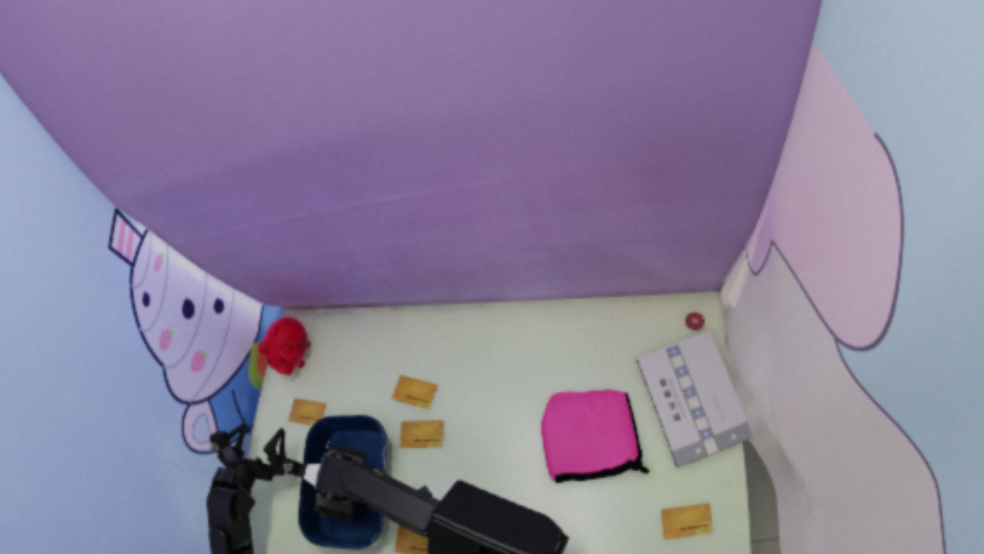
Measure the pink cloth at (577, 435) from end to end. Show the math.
Actual span ≈ 16.9 cm
Edge pixels: (543, 439), (636, 429)
Span in pixels = sqrt((636 - 543)^2 + (439 - 429)^2) = 94 px
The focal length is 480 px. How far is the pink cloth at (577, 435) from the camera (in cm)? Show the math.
Depth = focal length * actual span / span in pixels = 480 * 16.9 / 94 = 86.3 cm
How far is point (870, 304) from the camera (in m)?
0.369
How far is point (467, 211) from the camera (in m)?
0.684
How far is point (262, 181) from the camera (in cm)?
60.7
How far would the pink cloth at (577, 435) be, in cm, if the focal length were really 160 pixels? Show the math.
Depth = focal length * actual span / span in pixels = 160 * 16.9 / 94 = 28.8 cm
